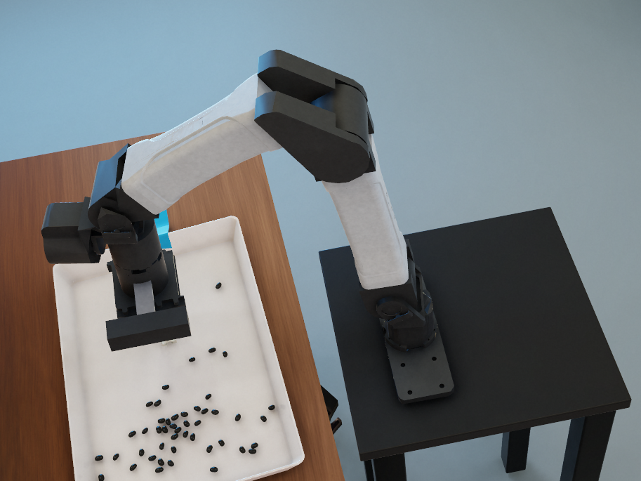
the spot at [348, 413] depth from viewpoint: 2.0 meters
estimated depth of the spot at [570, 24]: 2.7 meters
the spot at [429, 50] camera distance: 2.7 meters
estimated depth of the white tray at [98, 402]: 1.2 meters
